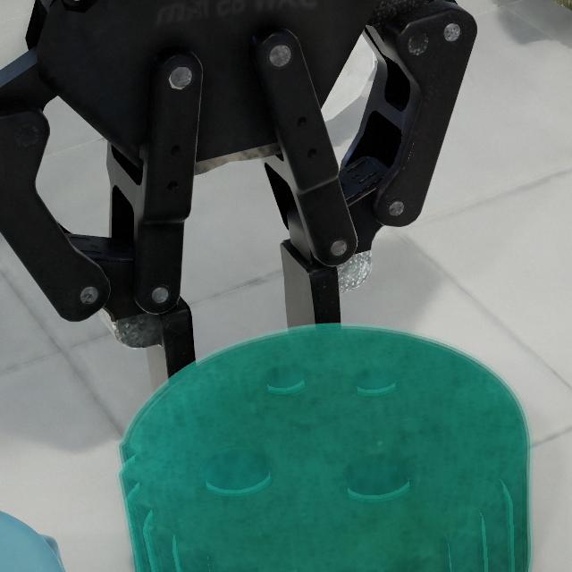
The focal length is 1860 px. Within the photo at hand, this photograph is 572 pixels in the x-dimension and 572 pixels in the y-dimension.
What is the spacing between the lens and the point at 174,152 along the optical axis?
1.446 feet

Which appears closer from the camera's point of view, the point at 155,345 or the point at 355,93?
the point at 155,345

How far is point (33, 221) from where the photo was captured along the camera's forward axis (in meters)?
0.437

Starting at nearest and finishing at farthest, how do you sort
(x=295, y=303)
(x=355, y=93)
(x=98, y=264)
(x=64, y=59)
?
(x=64, y=59) < (x=98, y=264) < (x=295, y=303) < (x=355, y=93)

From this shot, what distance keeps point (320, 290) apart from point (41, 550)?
0.433ft

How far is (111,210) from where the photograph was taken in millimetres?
472

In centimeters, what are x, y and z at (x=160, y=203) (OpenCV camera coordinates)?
(-3.0, -2.0, 44.4)

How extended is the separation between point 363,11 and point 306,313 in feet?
0.274

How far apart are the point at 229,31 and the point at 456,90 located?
0.063 m

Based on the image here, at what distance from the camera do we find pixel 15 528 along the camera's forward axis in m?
0.378

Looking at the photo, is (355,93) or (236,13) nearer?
(236,13)

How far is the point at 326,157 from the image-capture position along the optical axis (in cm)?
45.5

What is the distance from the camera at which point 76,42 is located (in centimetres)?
42.6

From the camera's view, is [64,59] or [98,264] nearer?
[64,59]

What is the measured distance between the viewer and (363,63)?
60.3 centimetres

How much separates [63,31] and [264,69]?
0.160 ft

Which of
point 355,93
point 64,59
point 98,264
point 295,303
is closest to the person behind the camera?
point 64,59

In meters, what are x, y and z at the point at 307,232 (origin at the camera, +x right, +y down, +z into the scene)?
(0.005, -0.013, 0.470)

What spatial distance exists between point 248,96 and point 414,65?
4.3 centimetres

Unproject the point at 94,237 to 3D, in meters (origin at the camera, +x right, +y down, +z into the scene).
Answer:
(-0.048, -0.012, 0.468)

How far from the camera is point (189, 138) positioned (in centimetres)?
44.0

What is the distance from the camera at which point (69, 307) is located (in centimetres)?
45.1
